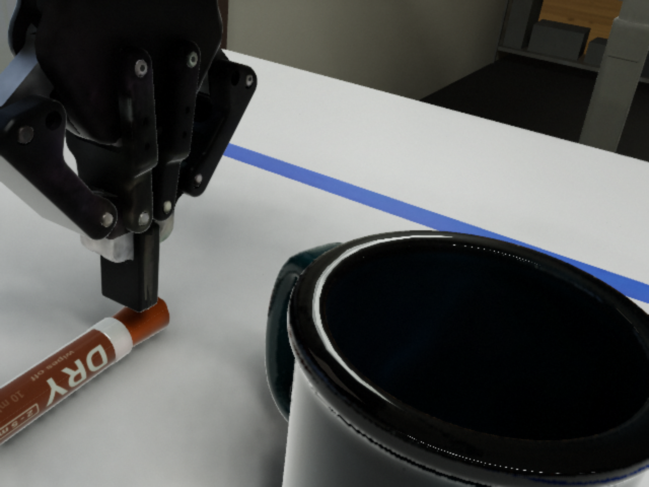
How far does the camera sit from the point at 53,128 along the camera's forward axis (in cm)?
19.9

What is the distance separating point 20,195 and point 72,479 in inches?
3.86

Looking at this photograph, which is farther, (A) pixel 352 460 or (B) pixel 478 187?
(B) pixel 478 187

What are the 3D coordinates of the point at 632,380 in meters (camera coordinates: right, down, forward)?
(0.082, 0.037, 0.179)

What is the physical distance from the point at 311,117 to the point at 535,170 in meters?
0.199

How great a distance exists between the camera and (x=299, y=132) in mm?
565

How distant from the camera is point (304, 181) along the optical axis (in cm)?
47.7

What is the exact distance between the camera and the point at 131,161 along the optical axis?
22.9 cm

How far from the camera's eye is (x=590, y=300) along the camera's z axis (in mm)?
199

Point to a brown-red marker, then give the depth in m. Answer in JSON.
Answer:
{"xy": [55, 374], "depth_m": 0.252}

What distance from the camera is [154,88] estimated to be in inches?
9.23

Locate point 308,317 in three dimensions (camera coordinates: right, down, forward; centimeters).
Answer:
(-0.4, 1.9, 17.1)

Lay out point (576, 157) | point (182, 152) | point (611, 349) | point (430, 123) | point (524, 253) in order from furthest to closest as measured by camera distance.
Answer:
point (430, 123)
point (576, 157)
point (182, 152)
point (524, 253)
point (611, 349)

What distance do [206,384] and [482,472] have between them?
16.8 centimetres

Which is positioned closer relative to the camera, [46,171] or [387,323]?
[46,171]

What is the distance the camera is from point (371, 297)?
8.43 inches

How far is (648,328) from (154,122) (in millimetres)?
167

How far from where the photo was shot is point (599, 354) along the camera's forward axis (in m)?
0.197
